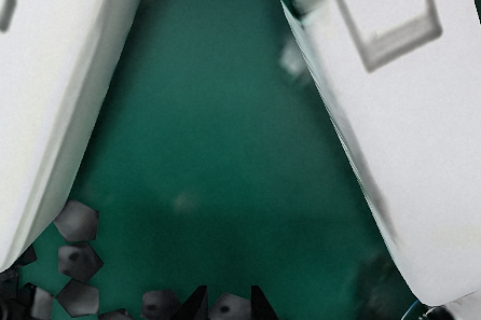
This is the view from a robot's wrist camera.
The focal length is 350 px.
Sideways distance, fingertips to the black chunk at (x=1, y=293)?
Left 4 inches.
